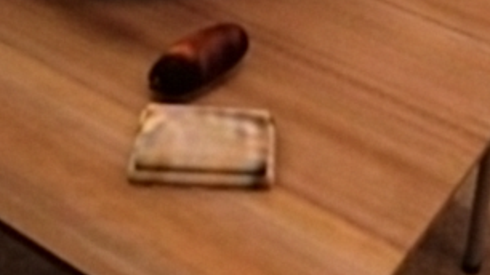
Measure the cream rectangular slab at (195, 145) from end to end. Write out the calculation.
Real span ≈ 10.5 cm
Edges: (134, 143), (273, 149)
Span in pixels = √((273 - 134)² + (149 - 143)²) = 139 px
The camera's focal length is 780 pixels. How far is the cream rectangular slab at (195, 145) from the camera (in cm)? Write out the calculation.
Depth = focal length · real span / span in pixels = 780 · 10.5 / 139 = 58.9 cm
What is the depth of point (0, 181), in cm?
56.2
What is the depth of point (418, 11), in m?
0.844
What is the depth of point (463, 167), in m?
0.640
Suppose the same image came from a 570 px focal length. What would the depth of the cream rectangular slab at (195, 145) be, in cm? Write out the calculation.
Depth = focal length · real span / span in pixels = 570 · 10.5 / 139 = 43.1 cm
